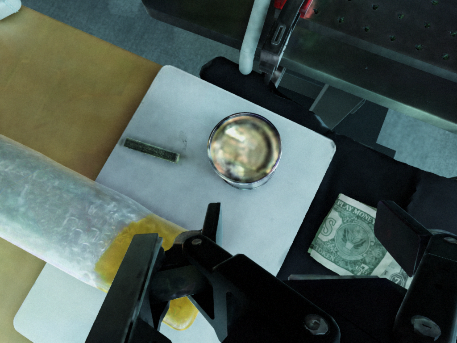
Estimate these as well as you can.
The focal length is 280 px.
[request] What's the minimum gripper opening that fits around the small tin at 245,153, in metres?
[reply] 0.066
[request] Can you measure the small tin at 245,153 to the dark bar at 165,152, in metres?
[reply] 0.093
[request] I want to know how far the dark bar at 165,152 is from the camera. (in metres)
[reply] 0.273
